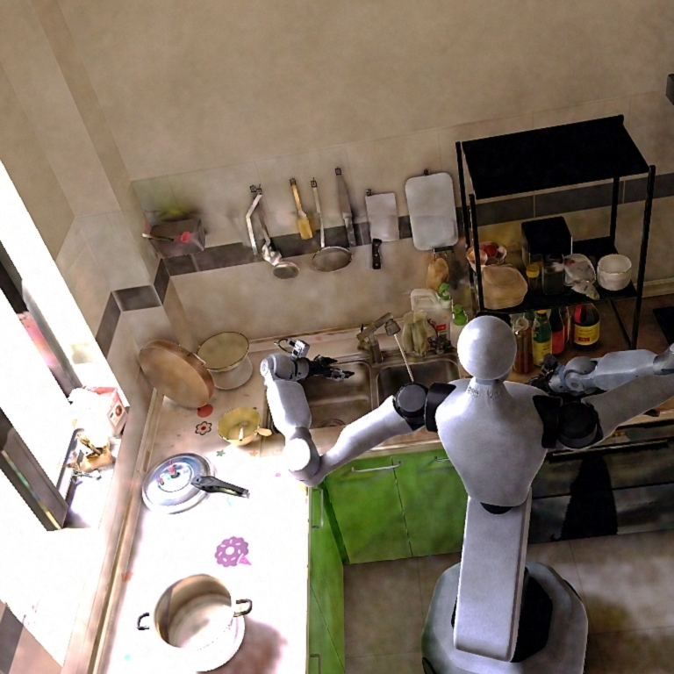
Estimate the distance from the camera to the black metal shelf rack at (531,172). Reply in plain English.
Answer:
Somewhere near 2.25 metres.
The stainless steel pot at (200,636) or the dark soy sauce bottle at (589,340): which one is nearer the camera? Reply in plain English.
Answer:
I'd say the stainless steel pot.
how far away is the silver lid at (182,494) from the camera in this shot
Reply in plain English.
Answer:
2.53 metres.
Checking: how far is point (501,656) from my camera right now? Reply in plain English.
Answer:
Depth: 2.22 metres.
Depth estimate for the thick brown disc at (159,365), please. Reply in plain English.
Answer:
That's 2.77 metres.
